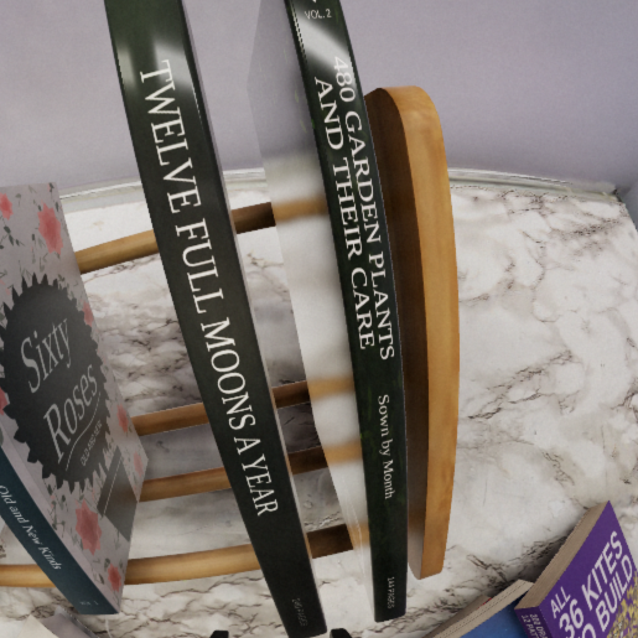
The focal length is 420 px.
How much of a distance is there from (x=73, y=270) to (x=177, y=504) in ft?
0.600

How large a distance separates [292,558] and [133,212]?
0.377 m

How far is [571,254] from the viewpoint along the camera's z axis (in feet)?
1.266

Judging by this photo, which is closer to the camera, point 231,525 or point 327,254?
point 327,254

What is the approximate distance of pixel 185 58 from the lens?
6.8 centimetres

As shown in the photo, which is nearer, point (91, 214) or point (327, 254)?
point (327, 254)

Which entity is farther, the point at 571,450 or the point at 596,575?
the point at 571,450

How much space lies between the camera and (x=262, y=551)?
11.2cm

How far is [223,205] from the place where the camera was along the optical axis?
0.261 ft

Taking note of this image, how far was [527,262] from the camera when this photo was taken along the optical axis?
378 millimetres

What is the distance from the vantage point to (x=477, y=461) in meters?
0.297

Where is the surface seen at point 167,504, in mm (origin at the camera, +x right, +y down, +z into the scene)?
(-110, 137, 274)

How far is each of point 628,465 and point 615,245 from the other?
24.0cm

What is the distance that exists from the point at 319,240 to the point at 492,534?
11.06 inches

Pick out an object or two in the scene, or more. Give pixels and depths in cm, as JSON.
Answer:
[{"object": "black book", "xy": [160, 60], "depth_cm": 6.7}]

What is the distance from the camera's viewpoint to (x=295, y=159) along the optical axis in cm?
11.0

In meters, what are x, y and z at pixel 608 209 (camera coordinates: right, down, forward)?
(0.356, -0.136, 0.420)

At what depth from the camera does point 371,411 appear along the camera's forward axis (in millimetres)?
101
